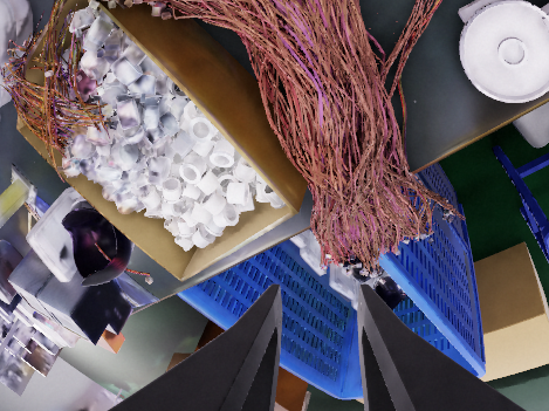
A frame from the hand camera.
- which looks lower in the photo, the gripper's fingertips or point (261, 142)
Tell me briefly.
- The gripper's fingertips are lower in the photo.
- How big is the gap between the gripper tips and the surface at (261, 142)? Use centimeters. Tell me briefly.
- Straight-line range from the fingertips to the surface at (261, 142): 18.9cm.
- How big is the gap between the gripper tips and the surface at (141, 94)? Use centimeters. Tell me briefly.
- Straight-line range from the fingertips to the surface at (141, 94): 23.0cm.
